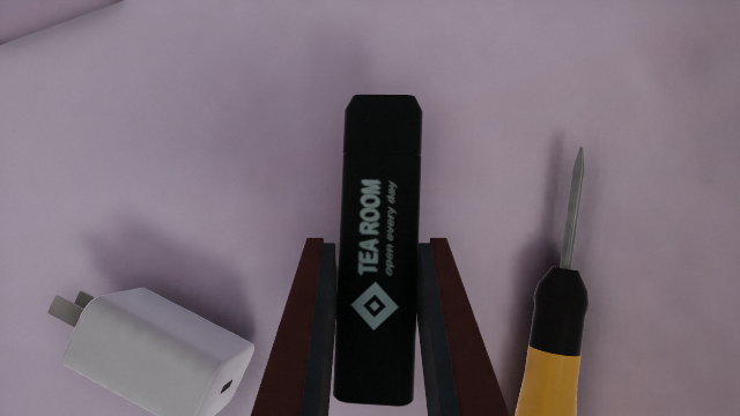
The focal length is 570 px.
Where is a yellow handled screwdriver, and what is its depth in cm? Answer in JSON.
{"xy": [557, 301], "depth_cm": 17.4}
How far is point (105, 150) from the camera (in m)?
0.22
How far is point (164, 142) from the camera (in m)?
0.21
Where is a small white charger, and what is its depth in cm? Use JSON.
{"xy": [176, 371], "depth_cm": 16.6}
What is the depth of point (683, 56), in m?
0.19
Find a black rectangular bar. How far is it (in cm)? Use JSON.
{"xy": [359, 354], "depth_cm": 14.4}
